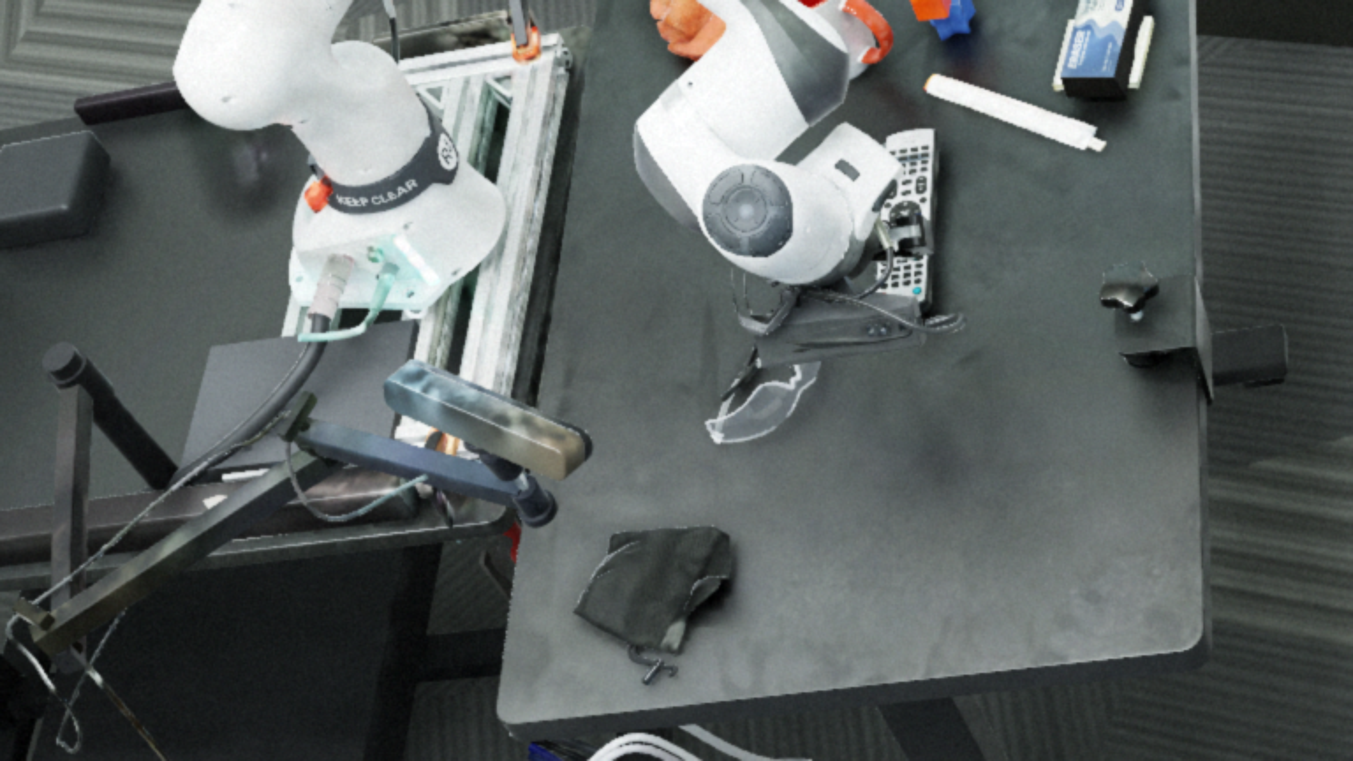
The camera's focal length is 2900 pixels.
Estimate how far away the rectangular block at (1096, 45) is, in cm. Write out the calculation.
Physical span: about 6.0 cm
Opposite edges: (1069, 39), (1134, 55)
Span in pixels = sqrt((1134 - 1069)^2 + (55 - 39)^2) = 67 px
Distance from the camera = focal length * physical span / span in pixels = 2900 * 6.0 / 67 = 259.7 cm
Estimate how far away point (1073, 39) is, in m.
2.608
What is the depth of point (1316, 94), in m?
3.597
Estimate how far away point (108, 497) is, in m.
2.738
